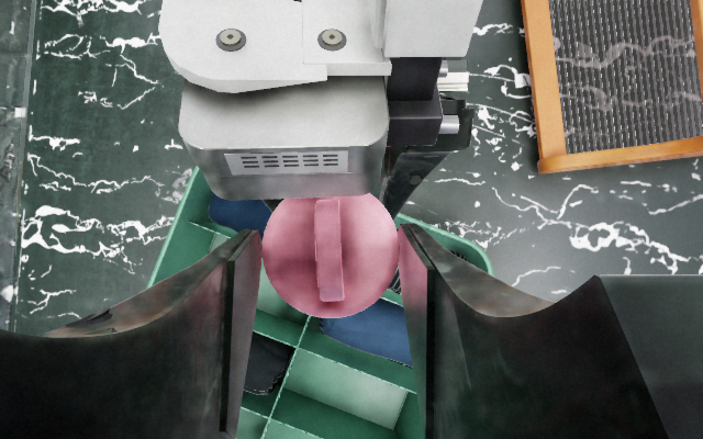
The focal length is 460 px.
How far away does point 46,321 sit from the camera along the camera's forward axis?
16.51 inches

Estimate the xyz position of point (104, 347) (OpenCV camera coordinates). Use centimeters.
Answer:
(-3.3, 1.7, 6.1)

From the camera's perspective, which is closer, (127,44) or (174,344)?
(174,344)

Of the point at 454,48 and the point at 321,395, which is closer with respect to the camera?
the point at 454,48

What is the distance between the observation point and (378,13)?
8.1 centimetres

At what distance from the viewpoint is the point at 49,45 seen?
42.2 cm

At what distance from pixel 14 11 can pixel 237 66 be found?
47.6cm

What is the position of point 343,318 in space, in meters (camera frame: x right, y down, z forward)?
(-0.007, 0.079, 0.363)

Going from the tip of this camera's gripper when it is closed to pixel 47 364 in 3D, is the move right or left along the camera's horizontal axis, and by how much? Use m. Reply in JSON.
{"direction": "left", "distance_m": 0.027}

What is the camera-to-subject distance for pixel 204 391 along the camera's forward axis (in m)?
0.10

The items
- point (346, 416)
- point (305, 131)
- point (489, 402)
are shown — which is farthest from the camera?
point (346, 416)

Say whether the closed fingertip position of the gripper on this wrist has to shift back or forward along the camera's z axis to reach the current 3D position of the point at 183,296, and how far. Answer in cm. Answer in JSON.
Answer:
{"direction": "back", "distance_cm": 5.4}

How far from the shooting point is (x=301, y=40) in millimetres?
93

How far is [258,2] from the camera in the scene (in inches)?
3.82

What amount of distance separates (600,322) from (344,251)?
0.329 feet

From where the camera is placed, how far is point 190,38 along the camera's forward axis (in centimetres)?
9.1

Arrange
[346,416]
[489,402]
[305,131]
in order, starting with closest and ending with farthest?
[489,402] → [305,131] → [346,416]

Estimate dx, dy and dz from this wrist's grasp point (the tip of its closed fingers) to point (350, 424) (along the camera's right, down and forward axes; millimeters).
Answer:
(6, 177, 249)

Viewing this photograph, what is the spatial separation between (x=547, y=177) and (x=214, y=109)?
1.283 feet

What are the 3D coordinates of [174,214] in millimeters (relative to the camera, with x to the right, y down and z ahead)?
(-163, -5, 421)

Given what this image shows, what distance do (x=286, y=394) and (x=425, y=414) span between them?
0.32 m

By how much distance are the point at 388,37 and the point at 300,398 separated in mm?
380

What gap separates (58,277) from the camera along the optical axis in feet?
1.38

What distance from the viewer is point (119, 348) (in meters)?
0.07

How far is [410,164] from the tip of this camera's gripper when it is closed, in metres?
0.05

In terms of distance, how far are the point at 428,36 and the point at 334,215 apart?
58 mm

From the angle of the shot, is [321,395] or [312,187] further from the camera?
[321,395]
